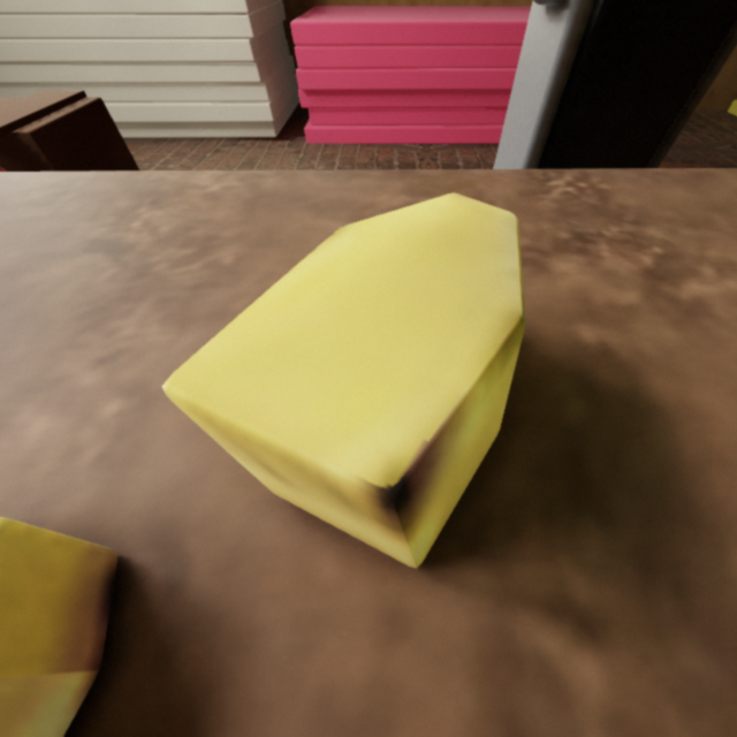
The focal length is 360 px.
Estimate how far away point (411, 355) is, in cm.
6.1
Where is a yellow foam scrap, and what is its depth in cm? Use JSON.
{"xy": [346, 409], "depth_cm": 5.3}
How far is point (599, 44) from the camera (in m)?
0.37
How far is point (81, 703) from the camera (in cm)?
6.7
